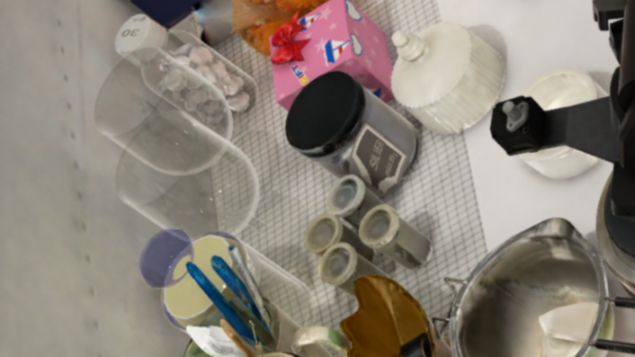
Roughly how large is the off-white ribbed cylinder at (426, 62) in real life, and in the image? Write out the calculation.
True size ≈ 9.7 cm
Endpoints: (392, 36), (489, 110)
Size in pixels = √((489 − 392)² + (110 − 36)²) = 122 px
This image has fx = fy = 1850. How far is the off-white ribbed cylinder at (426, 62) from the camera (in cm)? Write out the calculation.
Distance = focal length × true size / size in pixels = 1850 × 9.7 / 122 = 147.1 cm
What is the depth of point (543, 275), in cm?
128.7
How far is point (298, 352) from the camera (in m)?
1.333
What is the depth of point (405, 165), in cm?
145.5
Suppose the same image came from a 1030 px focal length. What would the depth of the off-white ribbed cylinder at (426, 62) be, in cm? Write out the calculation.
Distance = focal length × true size / size in pixels = 1030 × 9.7 / 122 = 81.9 cm
